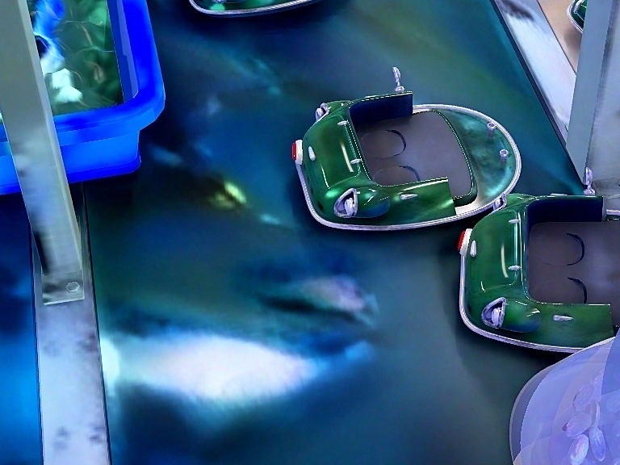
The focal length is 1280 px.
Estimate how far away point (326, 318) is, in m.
0.97
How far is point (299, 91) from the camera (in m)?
1.16
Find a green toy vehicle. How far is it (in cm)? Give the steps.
Position in the image: (389, 186)
Edge pixels: (300, 181), (497, 122)
Apparent size = √((497 − 300)² + (181 − 122)²) = 206 px
Physical size ≈ 17.4 cm
Distance from the camera = focal length × physical size ÷ apparent size = 1280 × 17.4 ÷ 206 = 108.1 cm
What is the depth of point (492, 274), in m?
0.92
